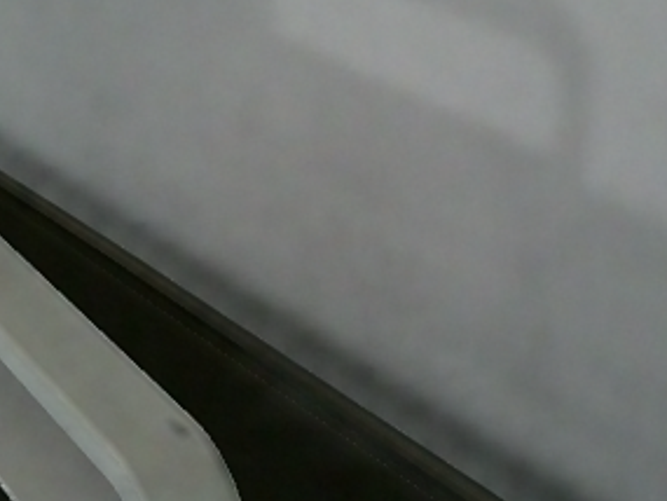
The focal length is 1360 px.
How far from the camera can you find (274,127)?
0.232m

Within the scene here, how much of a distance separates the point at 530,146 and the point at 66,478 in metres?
0.083

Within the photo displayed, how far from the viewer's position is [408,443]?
20.5cm

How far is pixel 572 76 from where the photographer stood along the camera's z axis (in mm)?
175

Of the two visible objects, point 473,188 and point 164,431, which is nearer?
point 164,431

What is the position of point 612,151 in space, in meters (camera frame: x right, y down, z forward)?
(0.035, -0.013, 0.173)

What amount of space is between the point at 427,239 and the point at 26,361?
68mm

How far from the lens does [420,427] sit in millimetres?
225

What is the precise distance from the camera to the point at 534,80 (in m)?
0.180

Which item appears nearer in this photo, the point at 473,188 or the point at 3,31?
the point at 473,188

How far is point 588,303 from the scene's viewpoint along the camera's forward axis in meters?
0.185

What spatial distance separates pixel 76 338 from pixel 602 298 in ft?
0.227

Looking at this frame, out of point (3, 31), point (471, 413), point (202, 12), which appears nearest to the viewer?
point (471, 413)

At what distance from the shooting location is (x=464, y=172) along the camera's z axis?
197mm

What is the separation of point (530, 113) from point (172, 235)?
10.8cm

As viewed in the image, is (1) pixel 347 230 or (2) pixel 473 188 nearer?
(2) pixel 473 188

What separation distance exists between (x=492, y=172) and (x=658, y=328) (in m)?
0.033

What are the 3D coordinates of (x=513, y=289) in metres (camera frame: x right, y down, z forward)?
(0.026, 0.005, 0.196)

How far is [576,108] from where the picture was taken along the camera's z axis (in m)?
0.176

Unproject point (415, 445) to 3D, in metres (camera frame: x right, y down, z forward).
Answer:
(0.012, 0.029, 0.205)

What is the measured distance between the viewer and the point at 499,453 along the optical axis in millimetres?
210

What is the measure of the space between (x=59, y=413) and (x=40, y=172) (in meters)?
0.163

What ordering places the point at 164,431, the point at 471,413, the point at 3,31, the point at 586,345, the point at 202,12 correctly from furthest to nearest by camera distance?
1. the point at 3,31
2. the point at 202,12
3. the point at 471,413
4. the point at 586,345
5. the point at 164,431
